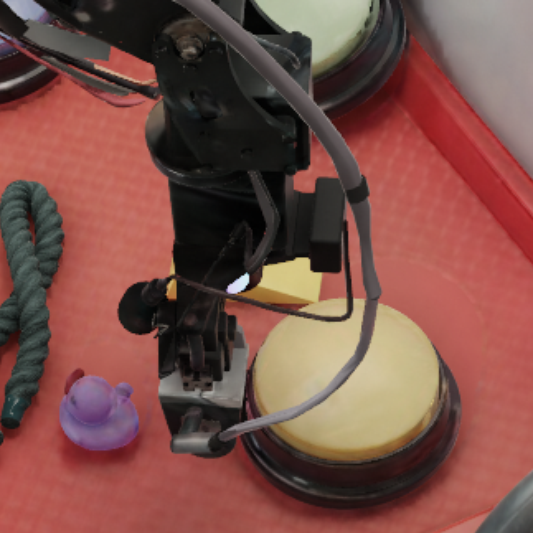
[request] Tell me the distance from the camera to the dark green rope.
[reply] It's about 79.1 centimeters away.
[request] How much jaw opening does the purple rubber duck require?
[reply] Around 3.2 centimeters across.
